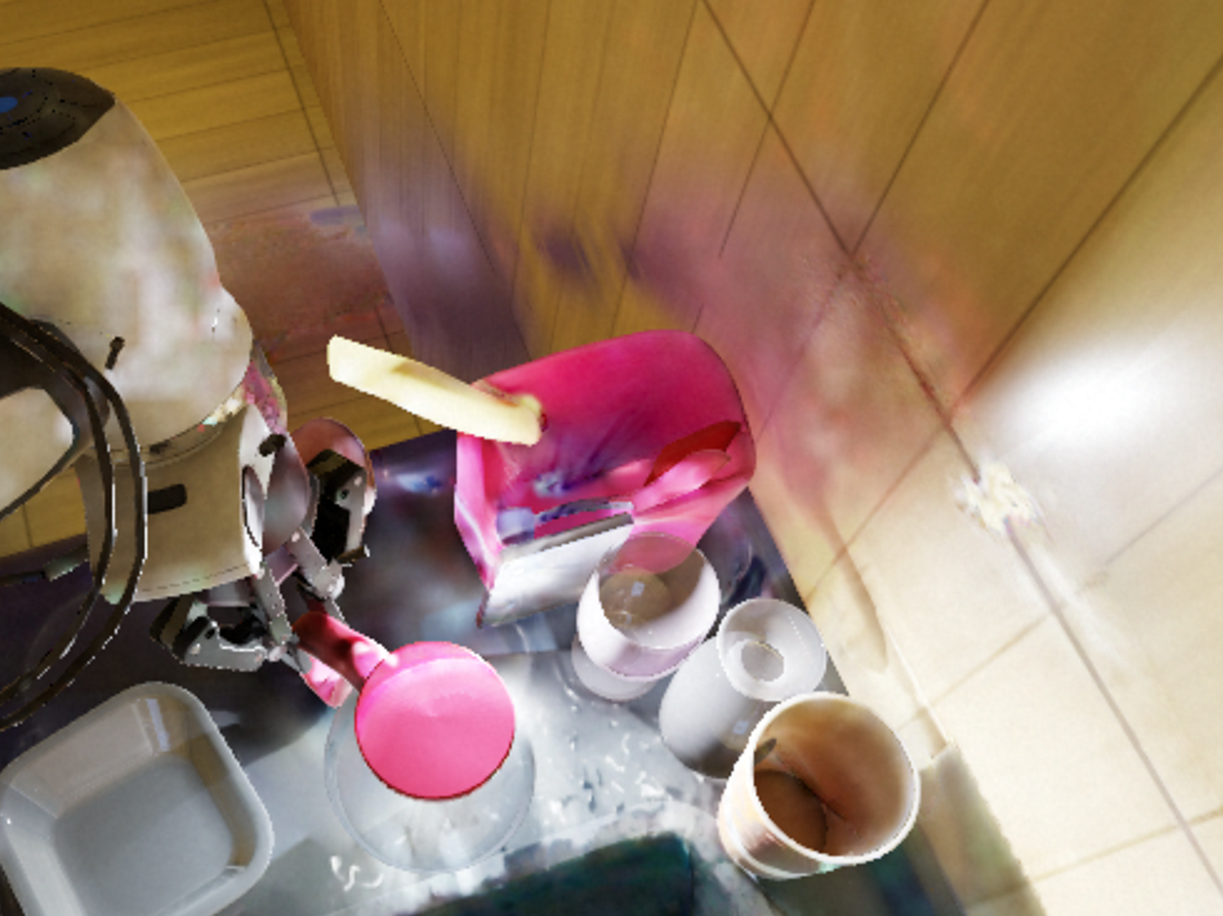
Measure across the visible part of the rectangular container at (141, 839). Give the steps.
Actual span: about 12.8 cm
Opposite edges: (17, 898), (236, 761)
Span in the image = sqrt((236 - 17)^2 + (898 - 761)^2) = 258 px
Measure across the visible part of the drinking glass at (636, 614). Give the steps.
Actual span: about 6.6 cm
Opposite edges: (586, 581), (693, 652)
Span in the image = sqrt((693 - 586)^2 + (652 - 581)^2) = 128 px
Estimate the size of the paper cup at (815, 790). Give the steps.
Actual span: about 8.4 cm
Opposite edges: (794, 696), (834, 868)
Span in the image = sqrt((834 - 794)^2 + (868 - 696)^2) = 177 px
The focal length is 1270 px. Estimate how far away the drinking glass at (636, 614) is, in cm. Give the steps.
Depth = focal length * actual span / span in the image = 1270 * 6.6 / 128 = 65.5 cm
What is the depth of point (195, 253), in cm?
46.6
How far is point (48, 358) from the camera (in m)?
0.404
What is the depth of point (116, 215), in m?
0.426
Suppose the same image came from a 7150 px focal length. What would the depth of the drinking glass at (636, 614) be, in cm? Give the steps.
Depth = focal length * actual span / span in the image = 7150 * 6.6 / 128 = 368.7 cm
